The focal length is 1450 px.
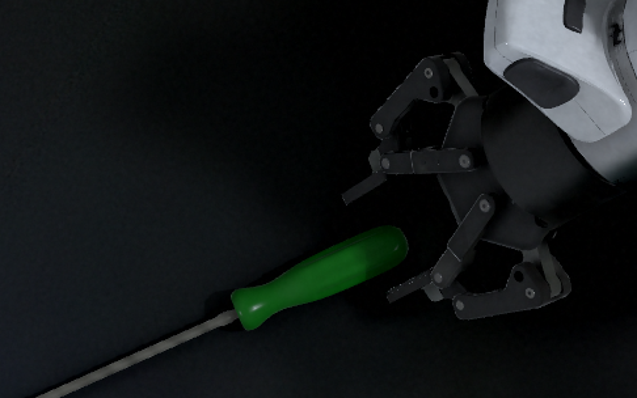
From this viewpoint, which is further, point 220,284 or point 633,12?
point 220,284

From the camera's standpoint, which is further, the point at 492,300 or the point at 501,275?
the point at 501,275

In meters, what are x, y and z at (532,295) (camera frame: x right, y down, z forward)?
(0.107, 0.048, 0.719)

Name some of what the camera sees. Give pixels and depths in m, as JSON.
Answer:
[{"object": "green handled screwdriver", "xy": [362, 265], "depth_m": 0.801}]

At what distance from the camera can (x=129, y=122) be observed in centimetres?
84.1

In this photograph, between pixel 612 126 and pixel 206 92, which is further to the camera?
pixel 206 92

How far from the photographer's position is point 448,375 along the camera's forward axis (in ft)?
2.669

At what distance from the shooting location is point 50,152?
0.840 meters

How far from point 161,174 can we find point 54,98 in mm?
77

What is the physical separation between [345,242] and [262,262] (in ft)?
0.166

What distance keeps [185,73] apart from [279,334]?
0.528 feet

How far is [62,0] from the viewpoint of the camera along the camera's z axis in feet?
2.799

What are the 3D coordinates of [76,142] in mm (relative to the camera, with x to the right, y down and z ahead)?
(-139, -33, 840)

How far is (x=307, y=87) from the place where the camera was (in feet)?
2.758

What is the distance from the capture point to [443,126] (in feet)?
2.738

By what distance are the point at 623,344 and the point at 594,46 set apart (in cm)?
24.0

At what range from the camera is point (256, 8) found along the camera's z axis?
2.784 feet

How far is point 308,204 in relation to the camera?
830mm
